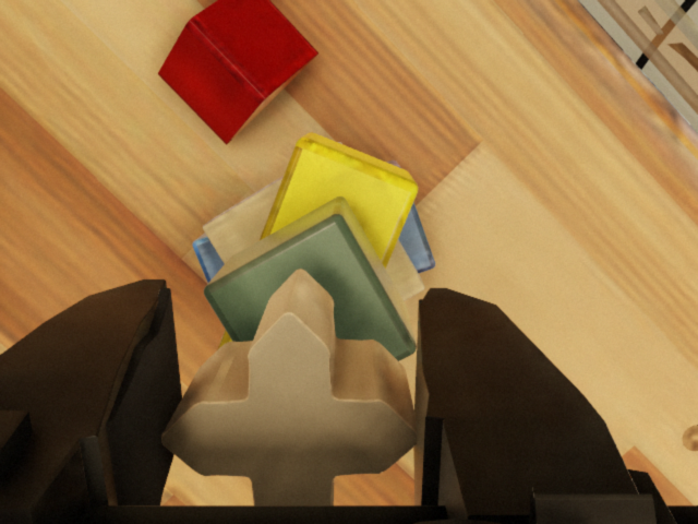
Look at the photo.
Where do I need to move, side to side and up and down, to be pointing at the red block @ [220, 62]? Use a full sentence.
To center the red block @ [220, 62] on the tool axis, the gripper moves 2.7 cm left and 2.5 cm up.
Please estimate how far the red block @ [220, 62] lies ahead of the gripper tips along its pointing axis. Use a full sentence.
Along where the gripper points, the separation between its tips and the red block @ [220, 62] is 11.1 cm.
